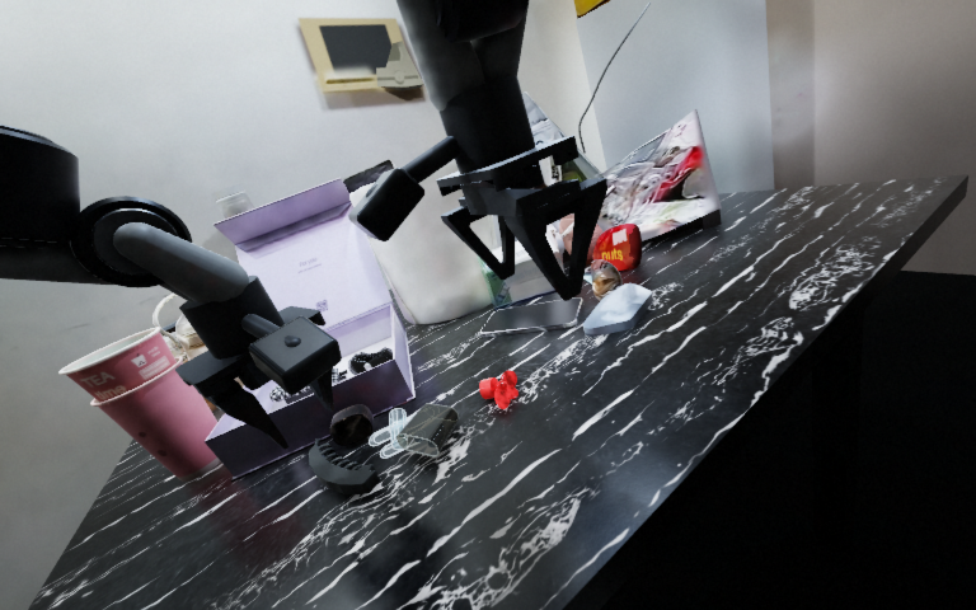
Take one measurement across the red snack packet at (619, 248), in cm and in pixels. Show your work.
Actual size ~ 7.6 cm
Opposite edges: (594, 248), (641, 248)
Apparent size = 641 - 594 = 47 px
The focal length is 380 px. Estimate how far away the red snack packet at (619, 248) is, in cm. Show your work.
Distance = focal length * actual size / apparent size = 380 * 7.6 / 47 = 61.4 cm
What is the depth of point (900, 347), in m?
1.196
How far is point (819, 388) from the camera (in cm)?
66.9
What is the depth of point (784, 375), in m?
0.312
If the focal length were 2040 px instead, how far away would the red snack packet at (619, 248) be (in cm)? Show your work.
Distance = focal length * actual size / apparent size = 2040 * 7.6 / 47 = 329.9 cm
